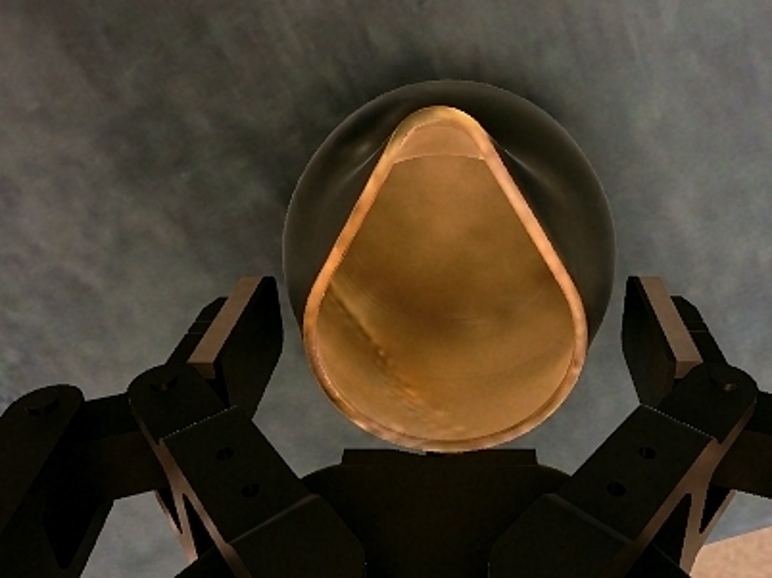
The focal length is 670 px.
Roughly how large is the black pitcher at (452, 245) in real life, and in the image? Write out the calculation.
True size ≈ 8.7 cm
Opposite edges: (371, 433), (517, 96)
Size in the image = √((517 − 371)² + (433 − 96)²) = 367 px
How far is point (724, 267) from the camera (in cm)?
21.6
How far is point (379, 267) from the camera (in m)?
0.212
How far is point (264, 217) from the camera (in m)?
0.209
